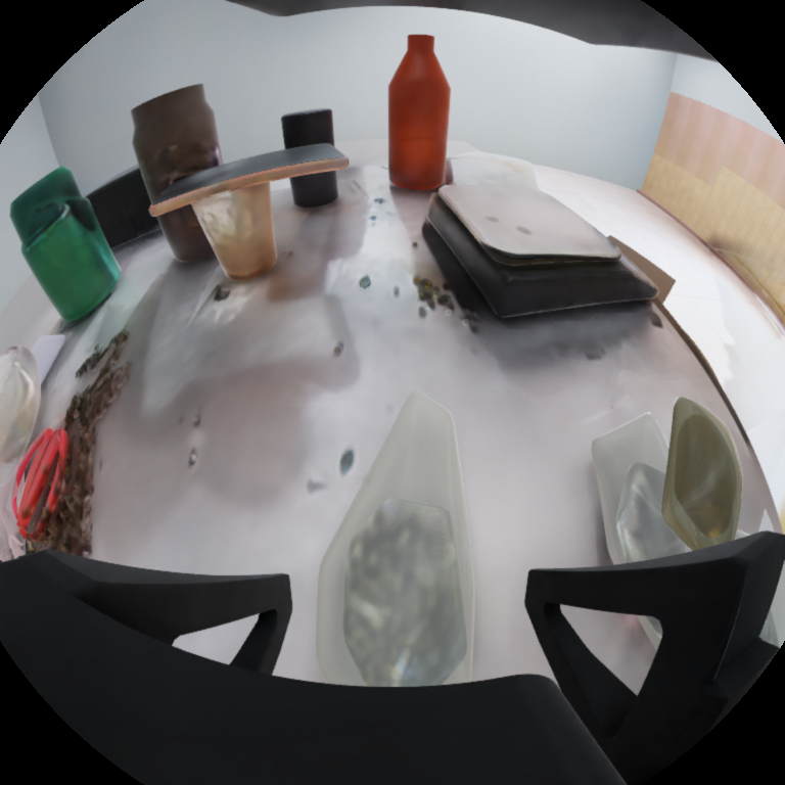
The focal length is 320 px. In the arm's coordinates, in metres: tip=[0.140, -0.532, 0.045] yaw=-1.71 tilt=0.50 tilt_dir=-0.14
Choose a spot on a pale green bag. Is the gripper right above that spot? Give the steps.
Pale green bag: pixel (383, 596)
Where the gripper would land: (409, 597)
Gap right in the image ≈ -0.009 m
Gap up in the image ≈ 0.001 m
Image right, in the arm's axes = (cos(yaw), sin(yaw)) = (cos(-1.71), sin(-1.71)) = (-0.139, -0.990)
Image up, in the arm's axes = (-sin(yaw), cos(yaw)) = (0.990, -0.139)
Move = gap right × image right + gap up × image up = -0.009 × (-0.139, -0.990) + 0.001 × (0.990, -0.139) = (0.002, 0.009) m
New position = tip + move = (0.140, -0.532) + (0.002, 0.009) = (0.142, -0.523) m
Distance to move = √(0.002² + 0.009²) = 0.009 m
Lined up (within 0.02 m)? 0.009 < 0.02, so yes
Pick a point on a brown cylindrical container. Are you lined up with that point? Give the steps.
Brown cylindrical container: pixel (162, 142)
Where the gripper would land: (409, 597)
Gap right in the image ≈ -0.214 m
Gap up in the image ≈ 0.283 m
Image right, in the arm's axes = (cos(yaw), sin(yaw)) = (cos(-1.71), sin(-1.71)) = (-0.139, -0.990)
Image up, in the arm's axes = (-sin(yaw), cos(yaw)) = (0.990, -0.139)
Move = gap right × image right + gap up × image up = -0.214 × (-0.139, -0.990) + 0.283 × (0.990, -0.139) = (0.310, 0.173) m
New position = tip + move = (0.140, -0.532) + (0.310, 0.173) = (0.450, -0.359) m
Distance to move = √(0.310² + 0.173²) = 0.355 m
Lined up (within 0.02 m)? 0.355 ≥ 0.02, so no
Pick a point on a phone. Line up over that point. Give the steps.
Phone: pixel (329, 158)
Where the gripper would land: (409, 597)
Gap right in the image ≈ -0.053 m
Gap up in the image ≈ 0.248 m
Image right, in the arm's axes = (cos(yaw), sin(yaw)) = (cos(-1.71), sin(-1.71)) = (-0.139, -0.990)
Image up, in the arm's axes = (-sin(yaw), cos(yaw)) = (0.990, -0.139)
Move = gap right × image right + gap up × image up = -0.053 × (-0.139, -0.990) + 0.248 × (0.990, -0.139) = (0.253, 0.018) m
New position = tip + move = (0.140, -0.532) + (0.253, 0.018) = (0.393, -0.514) m
Distance to move = √(0.253² + 0.018²) = 0.254 m
Lined up before the move (within 0.02 m)? 0.254 ≥ 0.02, so no
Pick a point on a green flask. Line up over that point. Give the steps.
Green flask: pixel (64, 247)
Where the gripper would land: (409, 597)
Gap right in the image ≈ -0.355 m
Gap up in the image ≈ 0.234 m
Image right, in the arm's axes = (cos(yaw), sin(yaw)) = (cos(-1.71), sin(-1.71)) = (-0.139, -0.990)
Image up, in the arm's axes = (-sin(yaw), cos(yaw)) = (0.990, -0.139)
Move = gap right × image right + gap up × image up = -0.355 × (-0.139, -0.990) + 0.234 × (0.990, -0.139) = (0.281, 0.319) m
New position = tip + move = (0.140, -0.532) + (0.281, 0.319) = (0.421, -0.213) m
Distance to move = √(0.281² + 0.319²) = 0.425 m
Lined up before the move (within 0.02 m)? 0.425 ≥ 0.02, so no
